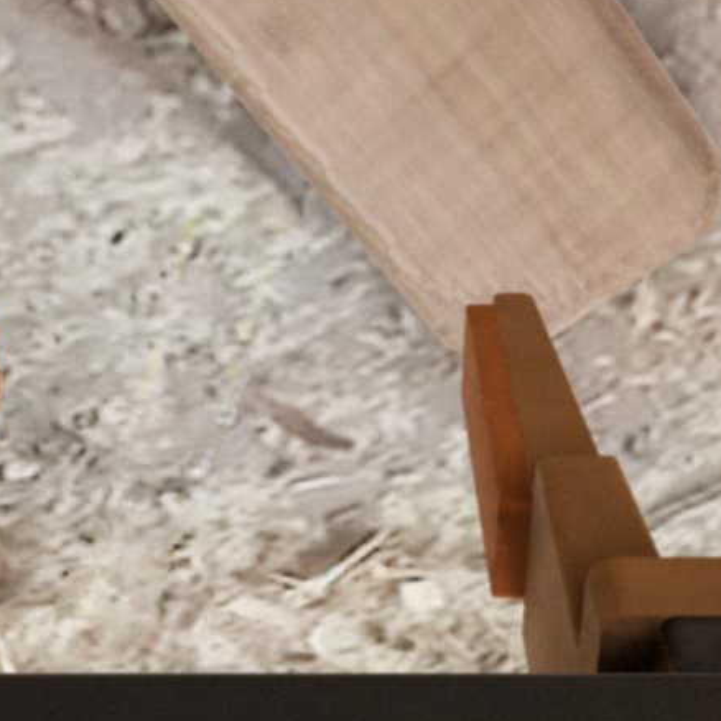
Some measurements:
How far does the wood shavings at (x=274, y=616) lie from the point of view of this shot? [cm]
Close to 24.9 cm.

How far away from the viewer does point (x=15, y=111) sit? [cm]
Roughly 20.1 cm.

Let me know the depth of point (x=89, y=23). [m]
About 0.195 m from the camera.

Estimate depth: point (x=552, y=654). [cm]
Around 11.8 cm.

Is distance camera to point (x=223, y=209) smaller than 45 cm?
Yep.

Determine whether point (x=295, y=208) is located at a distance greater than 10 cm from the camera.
Yep.

